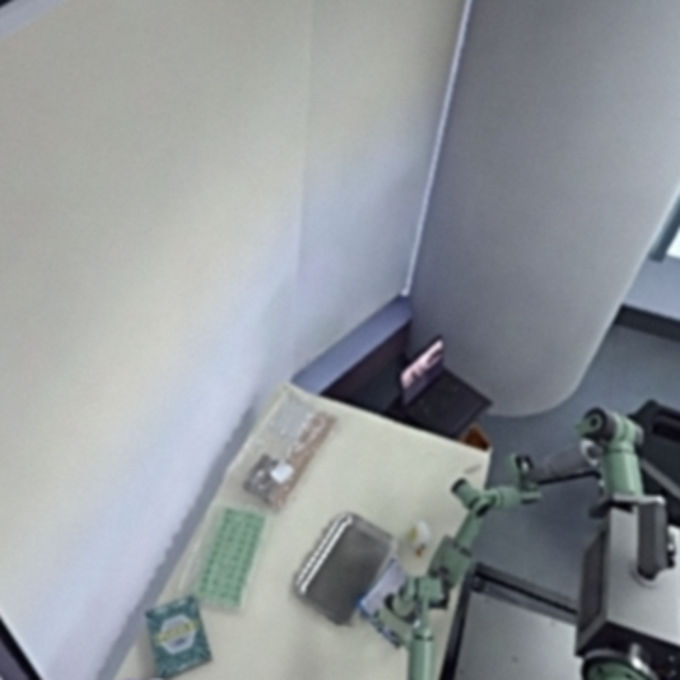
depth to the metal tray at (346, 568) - 2.14 meters.
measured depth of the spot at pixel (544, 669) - 2.37 meters.
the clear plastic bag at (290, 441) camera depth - 2.35 meters.
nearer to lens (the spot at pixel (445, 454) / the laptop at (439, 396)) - The spot at pixel (445, 454).
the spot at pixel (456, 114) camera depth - 2.63 meters.
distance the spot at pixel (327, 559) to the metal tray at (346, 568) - 0.06 meters.
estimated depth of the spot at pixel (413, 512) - 2.27 meters.
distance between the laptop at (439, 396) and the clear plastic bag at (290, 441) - 0.77 meters.
